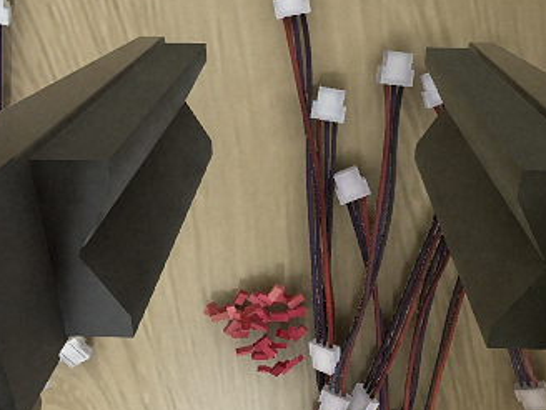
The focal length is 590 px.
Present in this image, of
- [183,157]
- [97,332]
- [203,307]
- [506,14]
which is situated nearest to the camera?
[97,332]

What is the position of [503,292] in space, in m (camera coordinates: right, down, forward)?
(0.025, 0.010, 0.063)

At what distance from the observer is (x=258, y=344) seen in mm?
196

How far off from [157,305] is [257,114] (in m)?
0.074

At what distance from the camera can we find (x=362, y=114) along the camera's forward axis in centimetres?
18.2

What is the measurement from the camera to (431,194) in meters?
0.095

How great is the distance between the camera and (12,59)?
0.183 metres

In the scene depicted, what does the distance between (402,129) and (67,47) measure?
0.342 feet

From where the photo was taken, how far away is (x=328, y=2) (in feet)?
0.570

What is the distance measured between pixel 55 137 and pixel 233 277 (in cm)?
14.1

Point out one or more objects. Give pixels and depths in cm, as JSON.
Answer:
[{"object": "wire assembly", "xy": [367, 404], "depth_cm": 19.8}]

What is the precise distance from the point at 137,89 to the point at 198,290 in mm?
130

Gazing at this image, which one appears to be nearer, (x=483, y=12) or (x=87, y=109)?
(x=87, y=109)

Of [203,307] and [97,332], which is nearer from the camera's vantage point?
[97,332]

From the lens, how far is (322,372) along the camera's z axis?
0.206 m

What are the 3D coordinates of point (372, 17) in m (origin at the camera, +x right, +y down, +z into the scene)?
(0.029, -0.055, 0.174)

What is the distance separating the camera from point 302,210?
19.2 cm

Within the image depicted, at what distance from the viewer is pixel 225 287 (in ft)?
0.658
